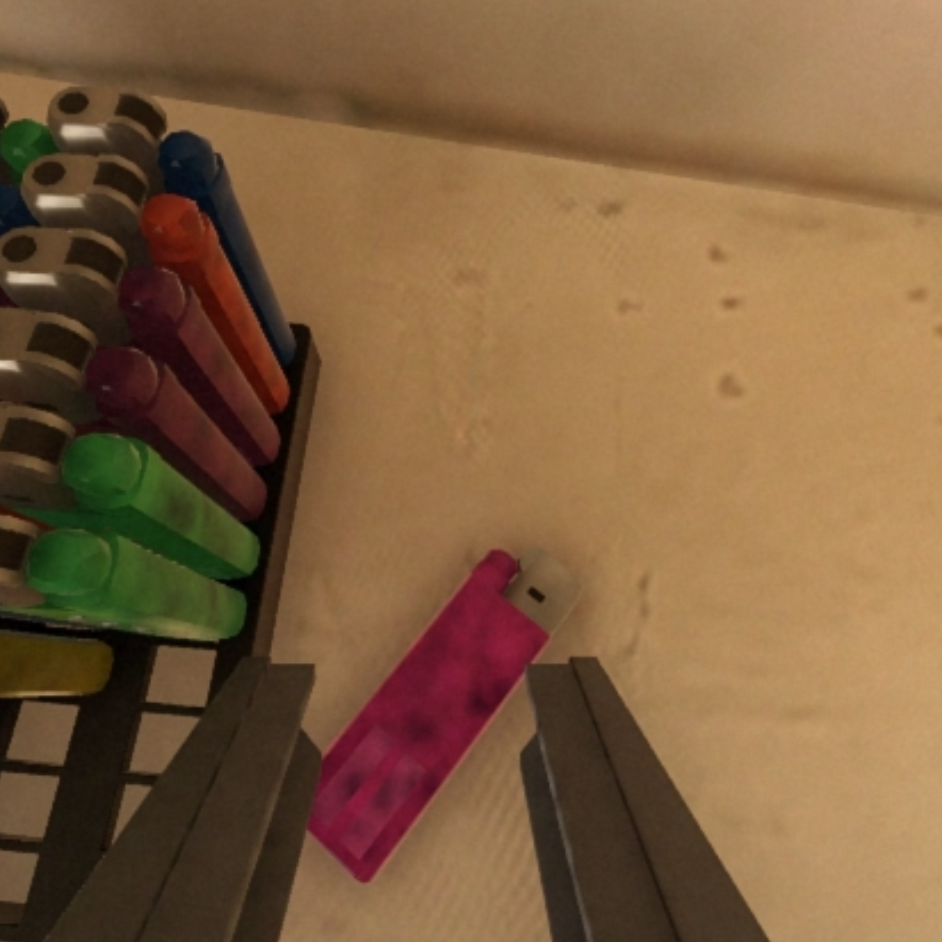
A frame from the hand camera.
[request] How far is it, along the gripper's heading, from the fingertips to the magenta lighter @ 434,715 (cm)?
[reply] approx. 1.9cm
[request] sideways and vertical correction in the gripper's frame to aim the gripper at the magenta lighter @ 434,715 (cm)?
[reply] 0.2cm right, then 1.5cm down
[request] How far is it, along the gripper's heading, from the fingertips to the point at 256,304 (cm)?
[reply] approx. 4.5cm
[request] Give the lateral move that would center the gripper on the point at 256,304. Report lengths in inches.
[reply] 1.4in left
